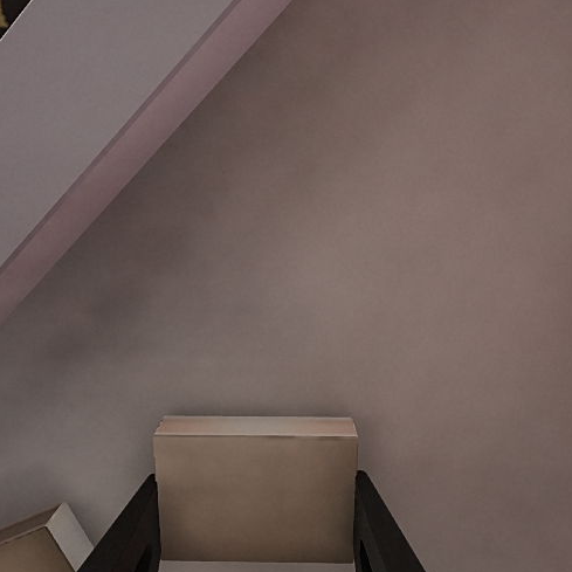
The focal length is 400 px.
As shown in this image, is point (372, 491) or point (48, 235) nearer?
point (48, 235)

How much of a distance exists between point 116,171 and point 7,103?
0.016m

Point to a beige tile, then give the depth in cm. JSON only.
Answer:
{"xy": [220, 510], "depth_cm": 10.5}

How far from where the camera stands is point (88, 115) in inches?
2.06

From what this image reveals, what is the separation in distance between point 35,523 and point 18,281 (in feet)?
0.281

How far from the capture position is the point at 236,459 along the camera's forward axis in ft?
0.335

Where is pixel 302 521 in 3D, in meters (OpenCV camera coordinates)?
(0.004, 0.062, 0.106)

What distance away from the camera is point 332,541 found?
0.350ft

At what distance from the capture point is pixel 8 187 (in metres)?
0.054

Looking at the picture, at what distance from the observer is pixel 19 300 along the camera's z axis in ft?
0.233

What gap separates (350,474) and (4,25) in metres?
0.117

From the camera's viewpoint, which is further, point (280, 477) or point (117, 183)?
point (280, 477)

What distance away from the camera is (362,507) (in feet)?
0.311

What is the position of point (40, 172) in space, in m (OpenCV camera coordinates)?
(-0.034, -0.016, 0.054)

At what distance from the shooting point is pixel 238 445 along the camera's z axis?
3.99 inches

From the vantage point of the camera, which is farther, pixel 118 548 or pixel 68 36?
pixel 118 548

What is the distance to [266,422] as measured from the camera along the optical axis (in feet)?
0.351
